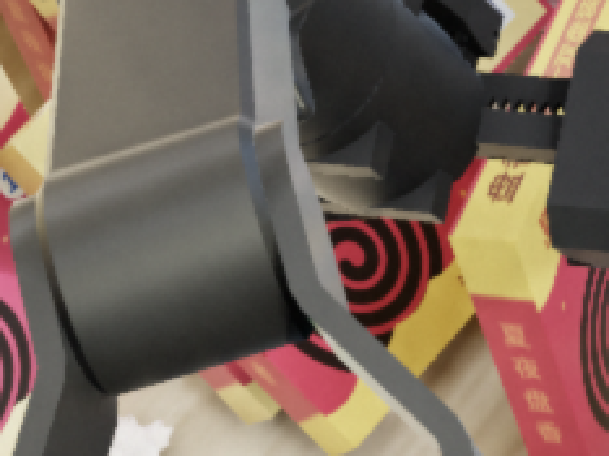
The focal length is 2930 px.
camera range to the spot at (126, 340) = 49 cm
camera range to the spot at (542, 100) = 80 cm
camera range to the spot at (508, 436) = 102 cm
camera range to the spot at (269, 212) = 48 cm
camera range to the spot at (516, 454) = 102 cm
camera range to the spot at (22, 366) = 107 cm
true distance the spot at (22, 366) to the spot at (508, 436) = 18 cm
